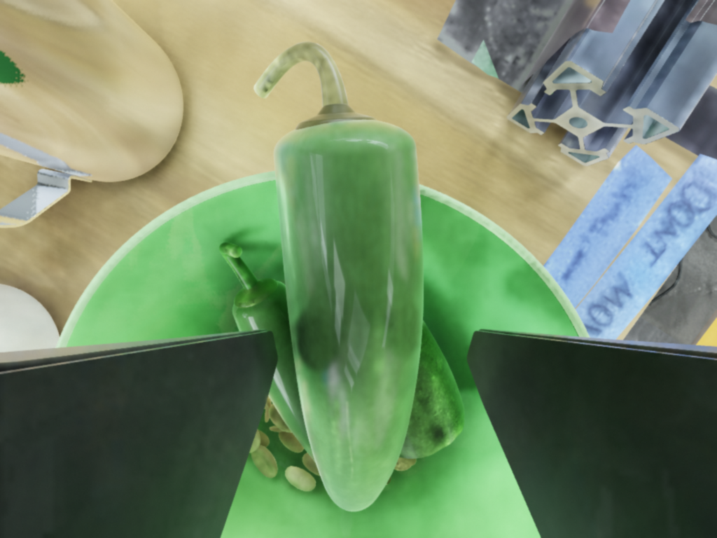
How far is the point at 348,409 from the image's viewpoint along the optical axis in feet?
0.228

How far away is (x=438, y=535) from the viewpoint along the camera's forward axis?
118mm

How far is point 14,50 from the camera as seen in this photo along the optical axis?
0.079 meters

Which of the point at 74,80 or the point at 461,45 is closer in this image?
the point at 74,80

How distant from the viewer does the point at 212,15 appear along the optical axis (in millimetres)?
144

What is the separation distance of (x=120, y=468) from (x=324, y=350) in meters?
0.037

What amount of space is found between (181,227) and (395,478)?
0.448ft

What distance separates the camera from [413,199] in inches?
2.23

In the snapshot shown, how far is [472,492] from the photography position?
0.390ft

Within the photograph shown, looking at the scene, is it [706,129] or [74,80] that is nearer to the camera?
[74,80]

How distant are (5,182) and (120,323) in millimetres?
128

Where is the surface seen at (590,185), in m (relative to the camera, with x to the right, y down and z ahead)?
(0.110, -0.040, 0.145)

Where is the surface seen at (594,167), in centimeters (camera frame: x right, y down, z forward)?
(11.1, -4.8, 14.5)

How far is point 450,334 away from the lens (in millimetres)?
135

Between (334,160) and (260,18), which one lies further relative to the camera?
(260,18)

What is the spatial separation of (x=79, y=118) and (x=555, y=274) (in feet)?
0.658

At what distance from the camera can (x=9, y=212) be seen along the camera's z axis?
0.115m
